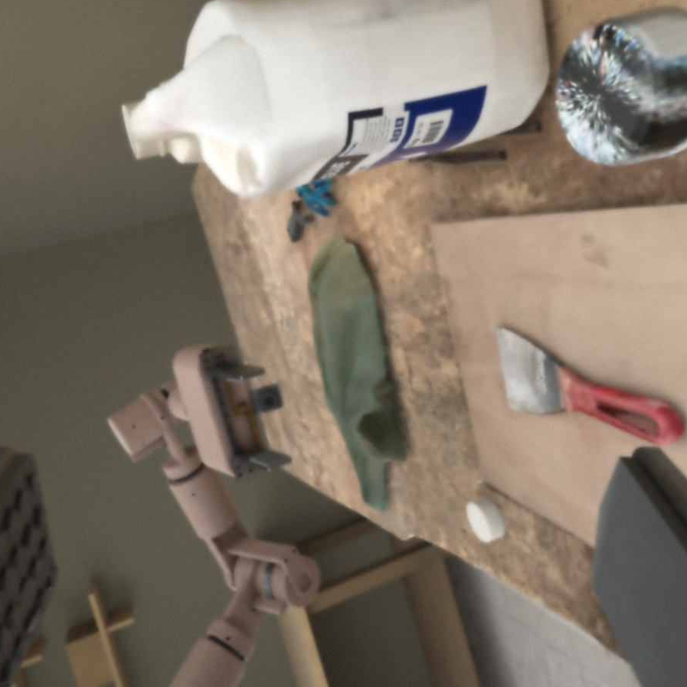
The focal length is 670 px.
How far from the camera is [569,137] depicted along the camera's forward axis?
0.481 ft

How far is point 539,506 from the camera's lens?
0.67 metres

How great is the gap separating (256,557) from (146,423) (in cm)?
24.0

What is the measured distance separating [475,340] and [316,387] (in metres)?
0.70

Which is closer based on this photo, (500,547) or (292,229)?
(500,547)

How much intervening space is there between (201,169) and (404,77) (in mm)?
1493

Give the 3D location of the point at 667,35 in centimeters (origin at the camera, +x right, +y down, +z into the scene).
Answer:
(5.9, -5.6, 12.4)

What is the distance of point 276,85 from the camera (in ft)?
1.30

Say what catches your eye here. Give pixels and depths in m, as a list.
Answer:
- white jug cap [485, 523]: 0.760 m
- red handled scraper [551, 381]: 0.569 m

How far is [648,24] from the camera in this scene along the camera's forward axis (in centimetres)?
12.6

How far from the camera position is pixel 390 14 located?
0.41m

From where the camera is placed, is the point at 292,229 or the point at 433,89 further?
the point at 292,229

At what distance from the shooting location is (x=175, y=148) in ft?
1.73

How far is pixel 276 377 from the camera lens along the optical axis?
1.69m

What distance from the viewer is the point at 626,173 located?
447 mm

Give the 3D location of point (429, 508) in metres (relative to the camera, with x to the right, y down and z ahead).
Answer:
(0.120, 0.233, 0.967)

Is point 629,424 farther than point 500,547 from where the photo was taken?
No
